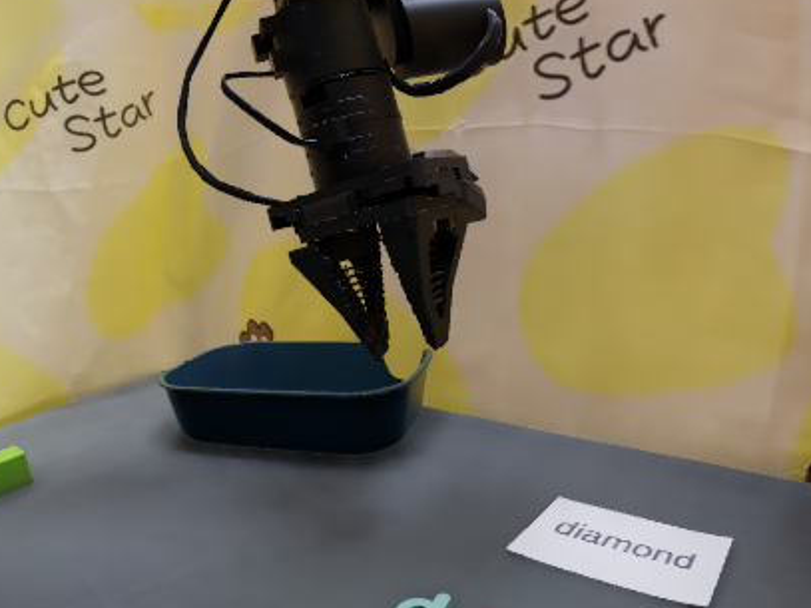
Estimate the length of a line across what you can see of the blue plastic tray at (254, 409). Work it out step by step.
Actual span ≈ 24.1 cm
Opposite edges: (159, 385), (421, 403)
Span in the image = sqrt((421 - 159)^2 + (403 - 385)^2) = 263 px
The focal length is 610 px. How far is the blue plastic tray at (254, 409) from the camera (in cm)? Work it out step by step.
Depth = focal length * actual span / span in the image = 610 * 24.1 / 263 = 55.9 cm
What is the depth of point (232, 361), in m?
0.67
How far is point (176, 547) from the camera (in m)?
0.39
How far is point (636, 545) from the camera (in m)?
0.35
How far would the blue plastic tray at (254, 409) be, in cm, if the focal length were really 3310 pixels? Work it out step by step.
Depth = focal length * actual span / span in the image = 3310 * 24.1 / 263 = 303.3 cm
